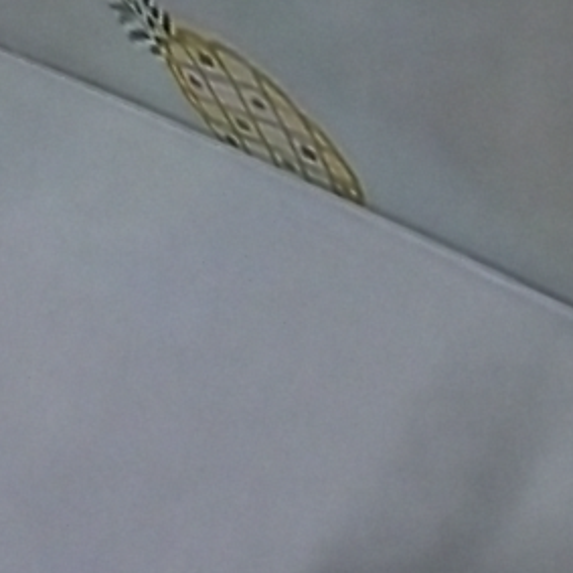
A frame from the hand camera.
What's the camera's distance to point [367, 379] in centimeters? Roughly is fine. approximately 22 centimeters
Which lies at the greater depth: point [94, 318] or point [132, 116]? point [132, 116]
Which is further off, point [454, 426] or point [11, 94]? point [11, 94]
farther from camera: point [49, 276] than point [501, 410]? yep
